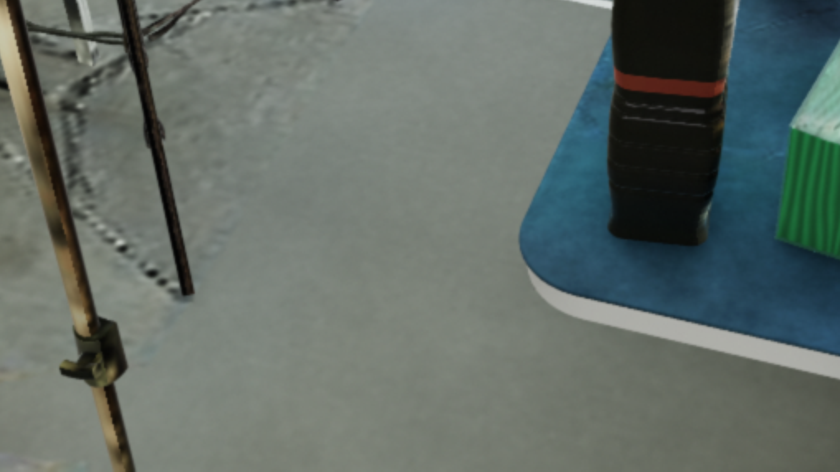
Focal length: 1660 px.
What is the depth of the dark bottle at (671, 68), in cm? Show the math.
Real size: about 6.4 cm
Opposite edges: (614, 62), (727, 75)
Size in pixels = sqrt((727 - 614)^2 + (75 - 62)^2) = 114 px
Distance = focal length * real size / size in pixels = 1660 * 6.4 / 114 = 93.2 cm
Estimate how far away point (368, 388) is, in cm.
187.2
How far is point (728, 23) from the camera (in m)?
0.901
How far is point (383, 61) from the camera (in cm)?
229.1
